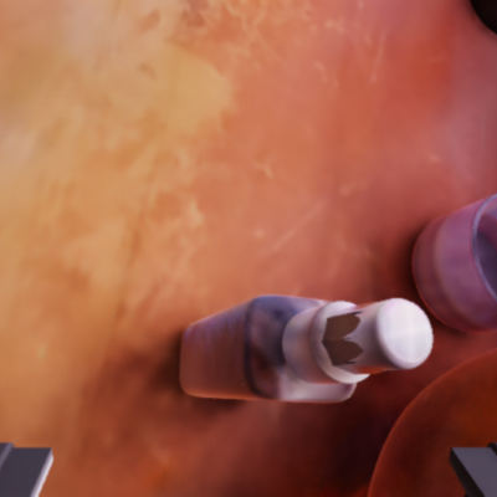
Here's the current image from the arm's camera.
**I need the approach-axis distance from the fingertips to the small spray bottle seen at x=209, y=344. Measure in mm. Tell me briefly.**
Around 88 millimetres to go.

**State the lateral offset of the small spray bottle seen at x=209, y=344 with respect to the gripper tips. Measure in mm. Tell me briefly.**
That's 8 millimetres left.

**How far am I from point x=382, y=319, measured at the fingertips (mm)? Tell me briefly.**
roughly 45 millimetres

**how much distance between gripper fingers and point x=454, y=380
Measure in mm. Tell me briefly.**
roughly 114 millimetres

